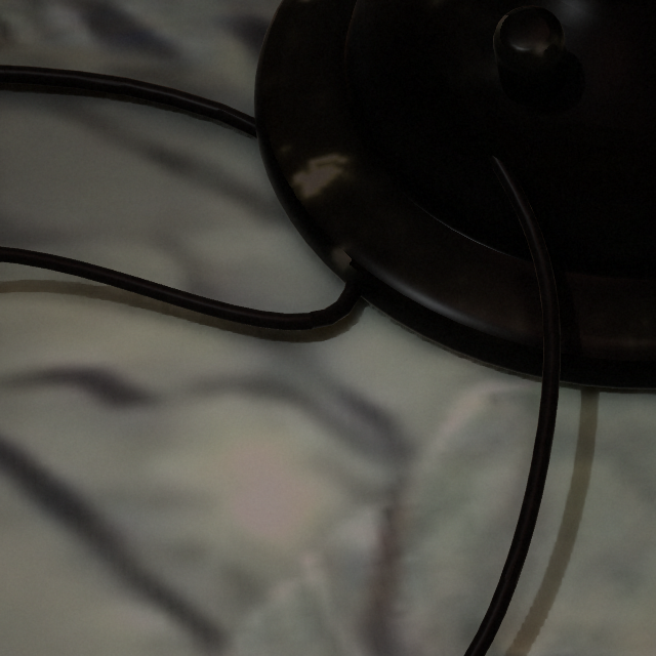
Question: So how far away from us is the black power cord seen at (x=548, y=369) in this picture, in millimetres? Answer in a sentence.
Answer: It's about 460 mm away.

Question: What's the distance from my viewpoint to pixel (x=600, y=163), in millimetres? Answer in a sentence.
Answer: The camera is 482 mm from pixel (x=600, y=163).

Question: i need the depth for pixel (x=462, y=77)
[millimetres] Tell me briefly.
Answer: Depth: 494 mm.

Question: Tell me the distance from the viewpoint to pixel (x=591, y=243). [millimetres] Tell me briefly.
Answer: Depth: 492 mm.

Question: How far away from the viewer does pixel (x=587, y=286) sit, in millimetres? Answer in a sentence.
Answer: It's roughly 497 mm from the lens.

